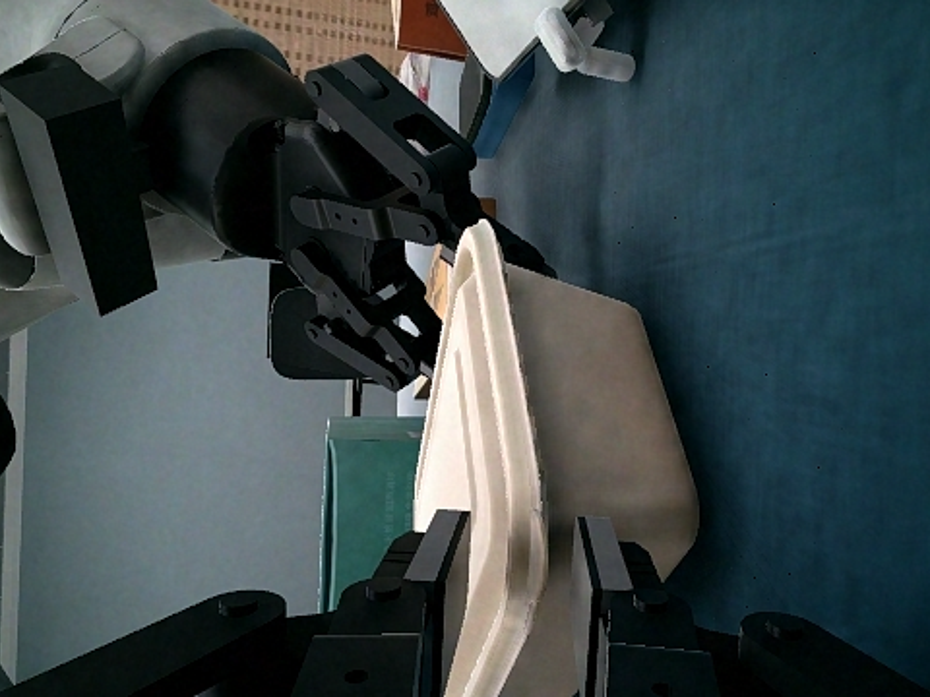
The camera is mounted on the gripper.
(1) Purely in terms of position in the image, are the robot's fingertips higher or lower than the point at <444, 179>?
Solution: Lower.
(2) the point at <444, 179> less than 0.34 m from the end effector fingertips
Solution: Yes.
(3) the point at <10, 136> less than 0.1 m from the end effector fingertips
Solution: No.
